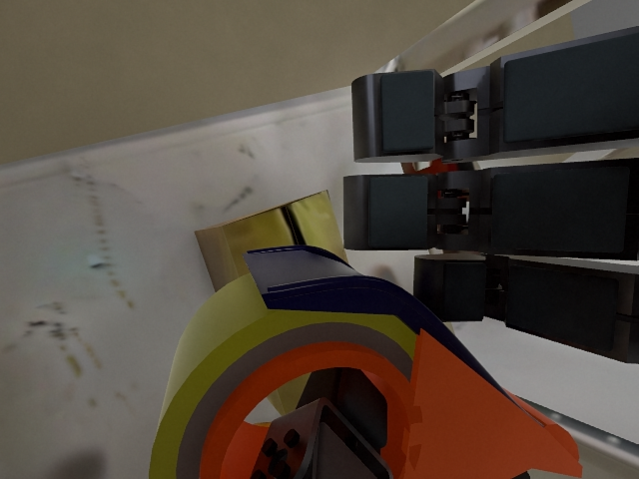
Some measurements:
So which is further, the surface at (329, 239) or the surface at (449, 191)?
Answer: The surface at (329, 239)
distance from camera to the surface at (396, 419)? No need to be exact. Don't use digits.
Answer: Eleven centimetres
Measure how far the surface at (332, 385) and the surface at (548, 330) are from each other. No need to be exact. Don't use digits.
Answer: Seven centimetres
